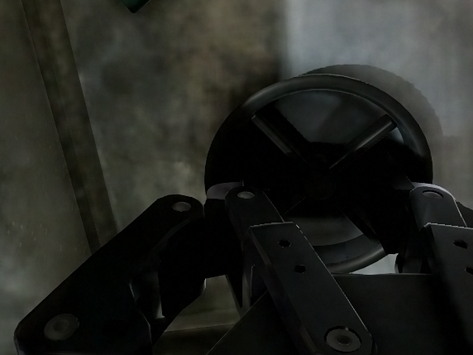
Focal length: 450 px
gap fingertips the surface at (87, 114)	88 mm
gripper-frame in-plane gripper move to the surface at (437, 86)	Right by 51 mm, up by 28 mm
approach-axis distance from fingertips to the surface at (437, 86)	15 mm
